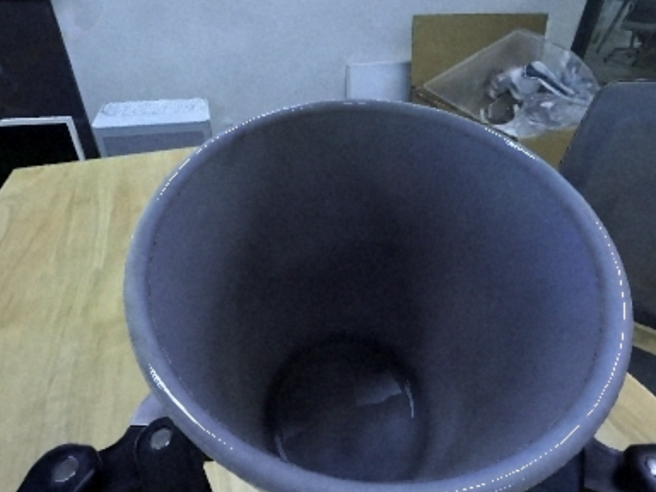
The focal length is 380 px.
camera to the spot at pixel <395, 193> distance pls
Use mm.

111 mm

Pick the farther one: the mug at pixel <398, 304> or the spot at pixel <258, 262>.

The mug at pixel <398, 304>

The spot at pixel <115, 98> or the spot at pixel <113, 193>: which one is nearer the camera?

The spot at pixel <113, 193>

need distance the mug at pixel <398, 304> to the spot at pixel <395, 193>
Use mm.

56 mm

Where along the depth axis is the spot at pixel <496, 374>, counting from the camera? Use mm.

96 mm

